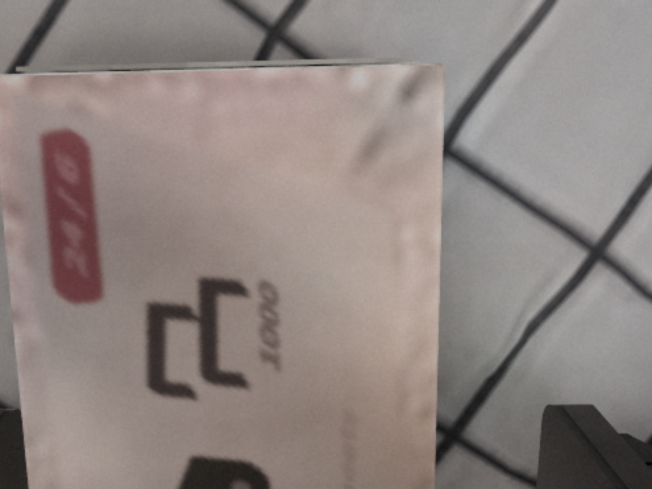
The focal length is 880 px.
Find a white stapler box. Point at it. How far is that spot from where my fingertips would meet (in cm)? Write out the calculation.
Where the fingertips would meet: at (283, 444), depth ≈ 15.3 cm
White stapler box: at (261, 393), depth ≈ 12.7 cm
Ahead = object depth − fingertip depth = 12.7 − 15.3 = -2.6 cm
Right of the fingertips ≈ -0.3 cm
Down from the fingertips ≈ -1.1 cm
Distance = √(ahead² + right² + down²) = √((-2.6)² + (-0.3)² + (-1.1)²) = 2.8 cm
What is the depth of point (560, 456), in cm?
13.6
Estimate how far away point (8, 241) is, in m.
0.120
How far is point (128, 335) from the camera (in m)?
0.124
